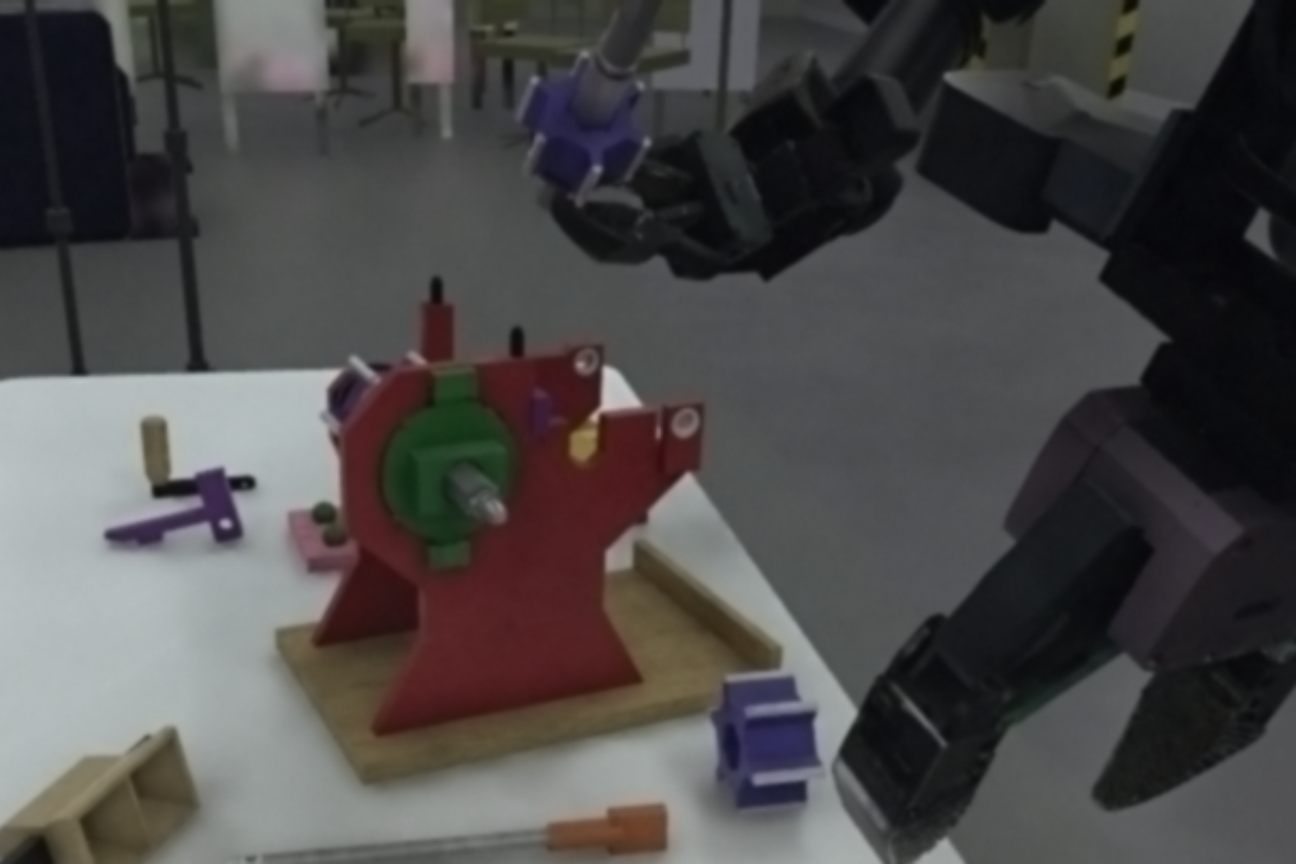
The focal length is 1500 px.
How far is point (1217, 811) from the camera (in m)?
2.179
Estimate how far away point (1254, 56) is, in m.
0.336
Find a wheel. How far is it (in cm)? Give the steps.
Location: (604, 152)
Edge pixels: (524, 96), (641, 162)
Apparent span = √((641 - 524)² + (162 - 96)²) = 134 px
True span ≈ 7.2 cm
Distance = focal length × true span / apparent span = 1500 × 7.2 / 134 = 80.6 cm
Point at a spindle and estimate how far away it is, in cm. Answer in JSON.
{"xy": [612, 832], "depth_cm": 72.1}
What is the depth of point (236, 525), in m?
1.058
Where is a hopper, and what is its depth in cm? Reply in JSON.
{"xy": [114, 820], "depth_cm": 71.4}
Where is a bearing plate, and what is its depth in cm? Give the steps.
Location: (443, 433)
Edge pixels: (395, 519), (498, 417)
Apparent span = √((498 - 395)² + (519 - 417)²) = 145 px
True span ≈ 7.2 cm
Distance = focal length × true span / apparent span = 1500 × 7.2 / 145 = 74.5 cm
